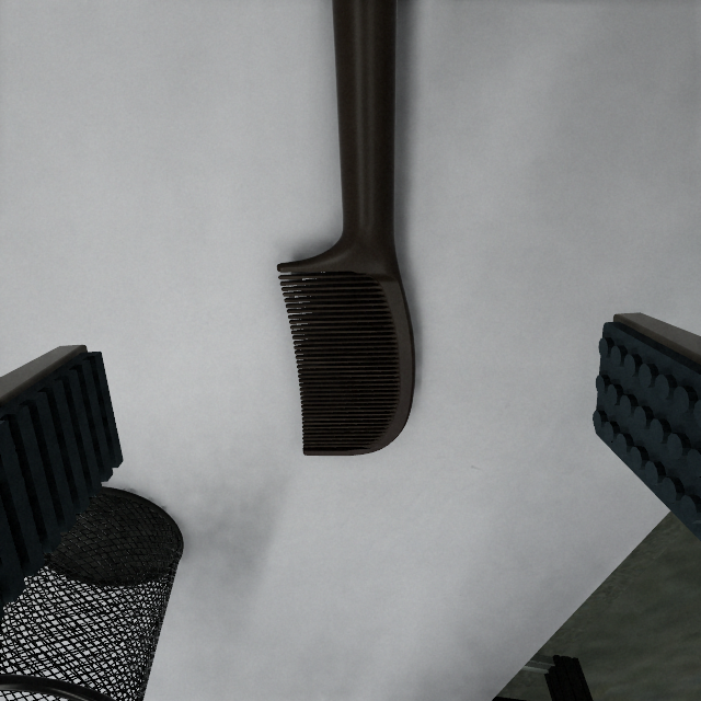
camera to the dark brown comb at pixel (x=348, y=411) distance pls 252 millimeters
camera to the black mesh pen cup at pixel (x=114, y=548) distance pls 310 millimeters
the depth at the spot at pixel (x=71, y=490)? 75 millimeters
